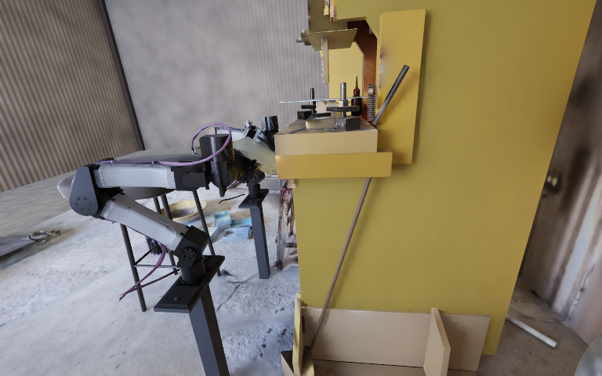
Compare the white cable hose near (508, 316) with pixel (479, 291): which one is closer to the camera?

Pixel (479, 291).

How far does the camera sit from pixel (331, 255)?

81.3 centimeters.

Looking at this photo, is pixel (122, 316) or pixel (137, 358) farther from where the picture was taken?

Pixel (122, 316).

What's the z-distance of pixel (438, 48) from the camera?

58.3 centimeters.

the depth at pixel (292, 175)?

65.6 centimeters.

